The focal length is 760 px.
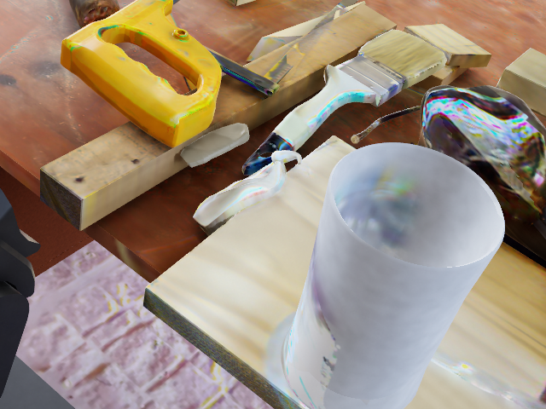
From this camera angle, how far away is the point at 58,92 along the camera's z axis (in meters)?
0.557

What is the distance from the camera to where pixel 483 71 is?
71.4cm

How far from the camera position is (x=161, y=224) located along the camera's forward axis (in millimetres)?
481

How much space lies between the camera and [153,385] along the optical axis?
137.0 cm

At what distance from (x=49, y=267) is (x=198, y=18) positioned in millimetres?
500

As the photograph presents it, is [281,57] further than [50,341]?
No

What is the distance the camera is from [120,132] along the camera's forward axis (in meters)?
0.492

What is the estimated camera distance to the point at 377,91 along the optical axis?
0.587 meters

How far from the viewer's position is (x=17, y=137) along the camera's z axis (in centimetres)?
51.2

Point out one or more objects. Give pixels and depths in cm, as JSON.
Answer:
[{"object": "white handled paintbrush", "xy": [388, 65], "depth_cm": 61.3}, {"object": "yellow handled hacksaw", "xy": [154, 111], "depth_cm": 48.1}, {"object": "translucent drinking glass", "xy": [336, 351], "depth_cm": 34.5}]

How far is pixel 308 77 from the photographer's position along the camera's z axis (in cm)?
59.8

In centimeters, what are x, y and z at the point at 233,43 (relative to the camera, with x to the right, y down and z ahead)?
(-3.4, -14.0, 65.8)

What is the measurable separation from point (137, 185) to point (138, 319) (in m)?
1.031

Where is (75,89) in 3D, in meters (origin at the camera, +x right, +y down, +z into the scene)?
(-0.146, -0.086, 0.564)

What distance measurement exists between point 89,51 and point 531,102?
0.364 meters

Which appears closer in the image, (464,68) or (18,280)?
(18,280)

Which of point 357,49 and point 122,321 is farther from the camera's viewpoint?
point 122,321

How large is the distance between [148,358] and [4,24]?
35.88 inches
